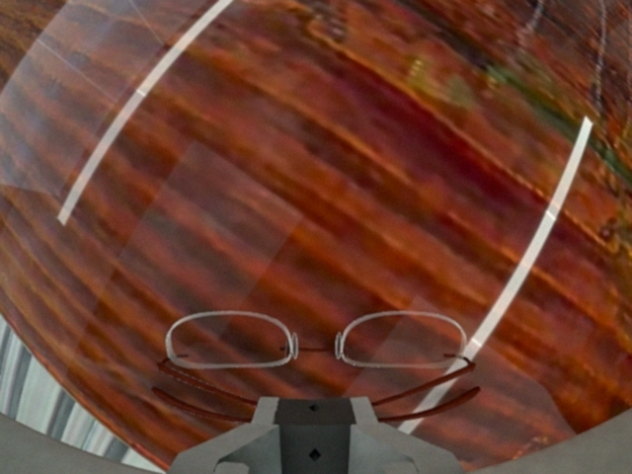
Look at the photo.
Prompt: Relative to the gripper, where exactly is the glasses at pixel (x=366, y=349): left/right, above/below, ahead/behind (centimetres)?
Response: right: 2.1 / up: 1.0 / forward: 3.6

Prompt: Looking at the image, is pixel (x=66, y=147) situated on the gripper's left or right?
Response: left

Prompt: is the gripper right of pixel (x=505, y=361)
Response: No

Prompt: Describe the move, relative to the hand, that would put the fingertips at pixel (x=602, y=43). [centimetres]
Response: right: 21.1 / up: 19.5 / forward: 4.3

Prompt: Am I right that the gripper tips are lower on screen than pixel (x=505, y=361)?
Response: Yes

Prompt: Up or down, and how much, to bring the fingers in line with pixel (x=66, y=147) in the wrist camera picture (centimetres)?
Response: up: 10.0

